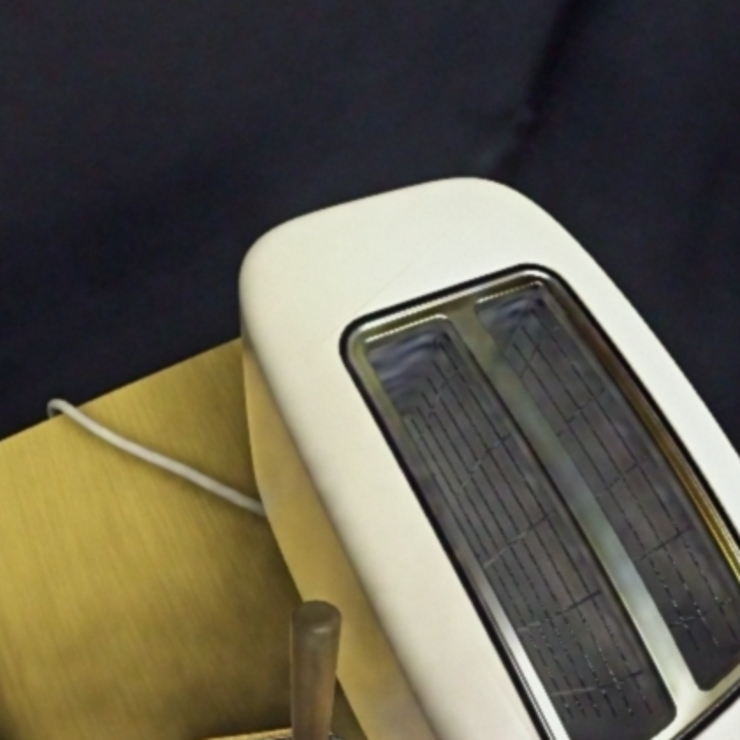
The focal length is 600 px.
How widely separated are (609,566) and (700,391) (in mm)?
842

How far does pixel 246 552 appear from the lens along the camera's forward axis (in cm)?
30.0

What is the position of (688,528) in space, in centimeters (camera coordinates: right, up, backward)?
(10.1, -4.8, -16.7)

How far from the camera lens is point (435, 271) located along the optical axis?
196mm

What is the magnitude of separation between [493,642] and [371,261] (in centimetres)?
12.2

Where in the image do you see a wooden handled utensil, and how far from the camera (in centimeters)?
(324, 628), 13.9 centimeters

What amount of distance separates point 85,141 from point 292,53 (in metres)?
0.173

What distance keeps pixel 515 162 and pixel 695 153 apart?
0.290 m

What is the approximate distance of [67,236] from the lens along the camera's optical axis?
0.418m

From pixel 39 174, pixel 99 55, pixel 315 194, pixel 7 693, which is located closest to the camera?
pixel 7 693

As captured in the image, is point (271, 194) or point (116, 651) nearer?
point (116, 651)

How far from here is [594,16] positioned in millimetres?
606

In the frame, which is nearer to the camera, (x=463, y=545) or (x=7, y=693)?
(x=463, y=545)

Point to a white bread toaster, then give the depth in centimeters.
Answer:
[514,700], 12.7 centimeters

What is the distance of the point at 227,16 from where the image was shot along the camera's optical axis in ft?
1.154

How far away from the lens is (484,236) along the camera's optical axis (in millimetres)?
208

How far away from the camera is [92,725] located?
0.783 ft

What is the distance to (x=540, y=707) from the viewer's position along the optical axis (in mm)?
129

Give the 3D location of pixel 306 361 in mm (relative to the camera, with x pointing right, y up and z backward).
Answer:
(-18, 3, -172)
